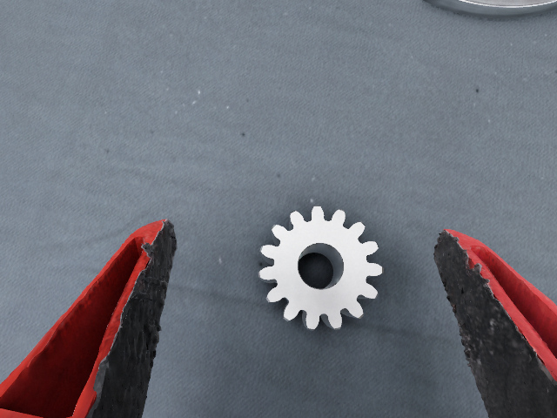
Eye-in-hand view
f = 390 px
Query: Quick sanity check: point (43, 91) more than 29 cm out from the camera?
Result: Nope.
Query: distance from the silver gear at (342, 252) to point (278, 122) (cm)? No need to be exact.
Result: Around 7 cm.
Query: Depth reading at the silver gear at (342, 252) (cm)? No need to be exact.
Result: Around 13 cm.
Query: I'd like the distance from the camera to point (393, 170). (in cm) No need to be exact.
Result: Around 17 cm.
